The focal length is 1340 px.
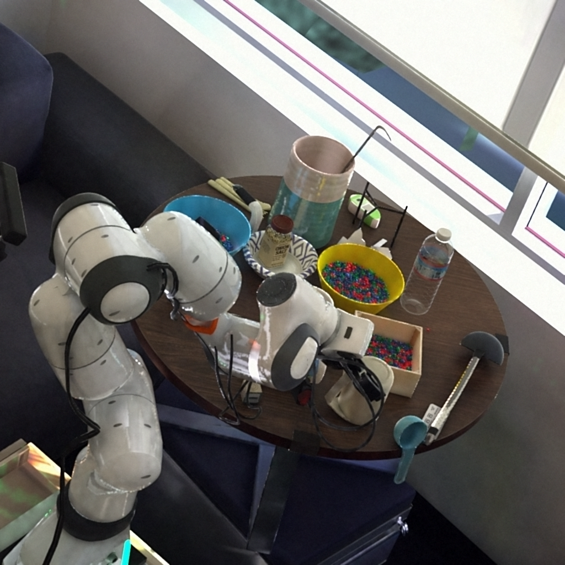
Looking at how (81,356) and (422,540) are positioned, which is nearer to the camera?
(81,356)

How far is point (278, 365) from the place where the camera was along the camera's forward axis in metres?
2.08

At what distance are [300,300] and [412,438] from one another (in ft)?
1.41

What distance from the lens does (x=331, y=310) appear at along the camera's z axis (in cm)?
217.9

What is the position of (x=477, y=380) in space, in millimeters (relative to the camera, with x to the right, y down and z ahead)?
(372, 188, 2548)

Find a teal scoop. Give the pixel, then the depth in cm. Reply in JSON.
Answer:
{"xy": [416, 428], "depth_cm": 238.2}

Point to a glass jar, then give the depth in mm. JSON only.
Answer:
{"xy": [278, 247], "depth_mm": 2598}

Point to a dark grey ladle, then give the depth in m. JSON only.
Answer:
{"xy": [479, 342], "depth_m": 2.526}

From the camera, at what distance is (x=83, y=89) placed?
3.76 meters

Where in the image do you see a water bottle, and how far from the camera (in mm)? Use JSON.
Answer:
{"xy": [430, 280], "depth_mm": 2581}

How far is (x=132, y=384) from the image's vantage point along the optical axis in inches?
80.91

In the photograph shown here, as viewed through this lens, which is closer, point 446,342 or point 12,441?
point 446,342

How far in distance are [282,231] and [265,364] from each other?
1.744 ft

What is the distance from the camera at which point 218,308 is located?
1945mm

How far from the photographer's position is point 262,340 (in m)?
2.10

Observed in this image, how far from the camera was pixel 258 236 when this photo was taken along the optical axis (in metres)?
2.65

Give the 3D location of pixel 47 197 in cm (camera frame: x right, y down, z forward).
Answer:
(-64.8, -23.5, 368.1)

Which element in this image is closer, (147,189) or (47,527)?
(47,527)

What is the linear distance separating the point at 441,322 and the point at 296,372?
62.3 centimetres

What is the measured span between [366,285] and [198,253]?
825 mm

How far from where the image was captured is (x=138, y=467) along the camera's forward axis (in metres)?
1.98
